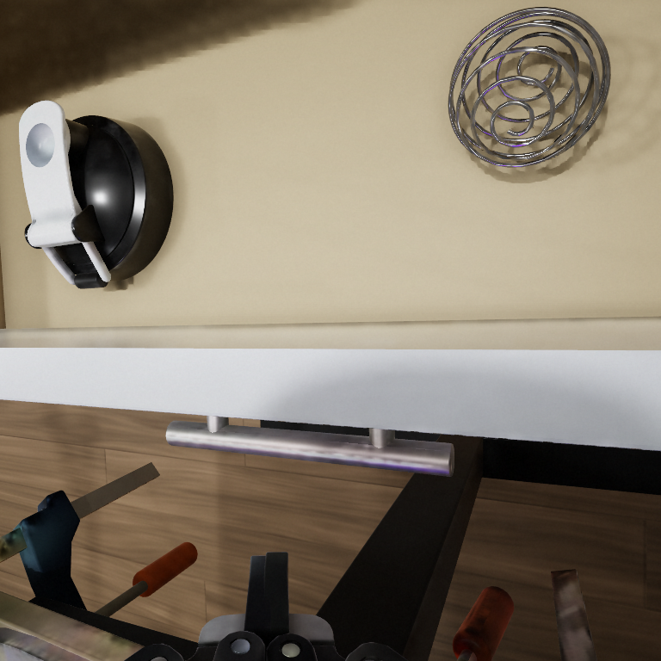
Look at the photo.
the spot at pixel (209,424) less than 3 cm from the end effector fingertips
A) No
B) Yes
A
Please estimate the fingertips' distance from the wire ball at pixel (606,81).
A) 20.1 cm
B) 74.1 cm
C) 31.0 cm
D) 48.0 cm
A
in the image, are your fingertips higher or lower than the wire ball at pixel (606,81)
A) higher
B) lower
B
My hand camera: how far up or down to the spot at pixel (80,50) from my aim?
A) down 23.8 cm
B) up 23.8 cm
B
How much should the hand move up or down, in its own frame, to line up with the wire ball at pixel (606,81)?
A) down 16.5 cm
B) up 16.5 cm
B
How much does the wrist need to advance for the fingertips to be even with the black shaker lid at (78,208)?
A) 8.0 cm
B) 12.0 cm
B
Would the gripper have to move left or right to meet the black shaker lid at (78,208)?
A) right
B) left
B
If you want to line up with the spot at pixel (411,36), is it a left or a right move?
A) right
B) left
A
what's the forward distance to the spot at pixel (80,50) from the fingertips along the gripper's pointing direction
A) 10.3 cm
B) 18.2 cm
B
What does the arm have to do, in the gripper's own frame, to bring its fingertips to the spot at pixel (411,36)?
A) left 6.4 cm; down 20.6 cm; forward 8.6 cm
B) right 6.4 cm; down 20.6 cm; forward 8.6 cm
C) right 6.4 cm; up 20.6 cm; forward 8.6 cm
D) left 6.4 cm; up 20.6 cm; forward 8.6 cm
C
